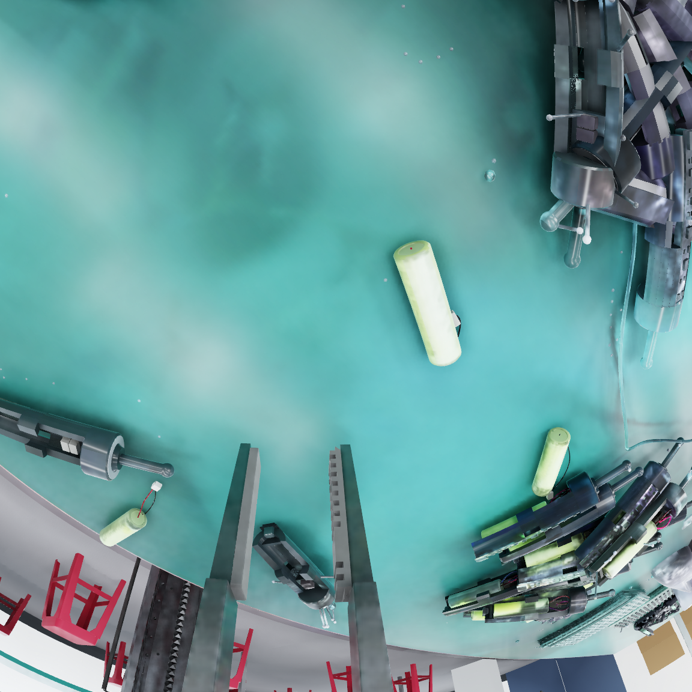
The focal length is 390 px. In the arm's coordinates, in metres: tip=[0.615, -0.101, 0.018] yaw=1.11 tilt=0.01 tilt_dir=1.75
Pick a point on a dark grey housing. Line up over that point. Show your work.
Dark grey housing: at (12, 423)
Going straight down, the gripper lands at: (297, 386)
Offset right in the image ≈ -0.168 m
Offset up in the image ≈ -0.031 m
Image right, in the arm's axes = (cos(yaw), sin(yaw)) = (cos(1.11), sin(1.11)) = (0.445, 0.896)
Image up, in the arm's axes = (-sin(yaw), cos(yaw)) = (-0.896, 0.445)
Move = offset right × image right + offset up × image up = -0.168 × (0.445, 0.896) + (-0.031) × (-0.896, 0.445) = (-0.047, -0.164) m
Goal = tip + move = (0.615, -0.101) + (-0.047, -0.164) = (0.568, -0.265) m
Length of the move = √((-0.047)² + (-0.164)²) = 0.171 m
Lined up before the move (within 0.02 m)? 0.171 ≥ 0.02, so no
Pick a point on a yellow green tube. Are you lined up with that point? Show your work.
Yellow green tube: at (424, 297)
Going straight down, the gripper lands at: (297, 386)
Offset right in the image ≈ 0.048 m
Offset up in the image ≈ 0.050 m
Image right, in the arm's axes = (cos(yaw), sin(yaw)) = (cos(1.11), sin(1.11)) = (0.445, 0.896)
Image up, in the arm's axes = (-sin(yaw), cos(yaw)) = (-0.896, 0.445)
Move = offset right × image right + offset up × image up = 0.048 × (0.445, 0.896) + 0.050 × (-0.896, 0.445) = (-0.023, 0.065) m
Goal = tip + move = (0.615, -0.101) + (-0.023, 0.065) = (0.592, -0.036) m
Length of the move = √((-0.023)² + 0.065²) = 0.069 m
Lined up (within 0.02 m)? 0.069 ≥ 0.02, so no
